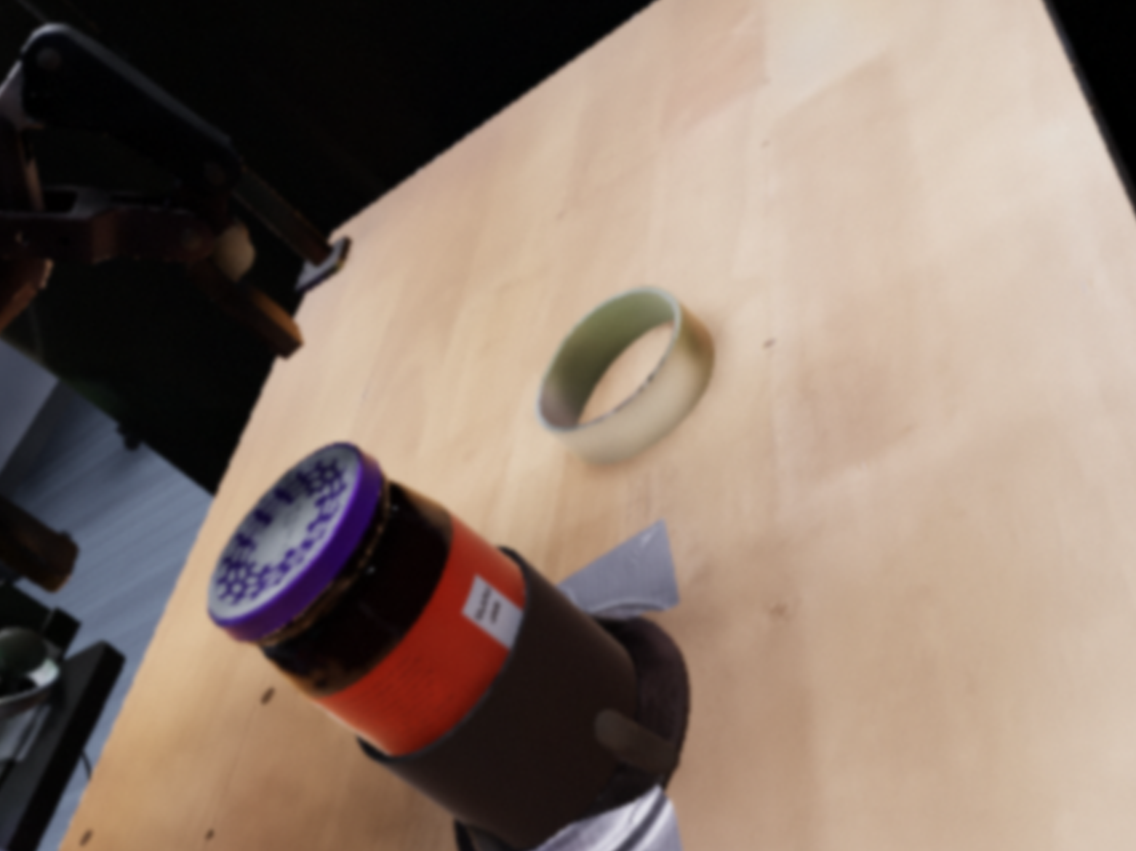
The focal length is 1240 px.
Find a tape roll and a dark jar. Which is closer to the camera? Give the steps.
Tape roll: pixel (697, 364), depth ≈ 52.6 cm
Dark jar: pixel (401, 673), depth ≈ 36.0 cm
Compare the depths: 36.0 < 52.6
Answer: dark jar
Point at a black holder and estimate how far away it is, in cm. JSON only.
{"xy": [537, 769], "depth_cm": 38.2}
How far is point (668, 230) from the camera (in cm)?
64.8
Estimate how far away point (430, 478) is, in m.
0.641
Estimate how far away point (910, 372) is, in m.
0.446
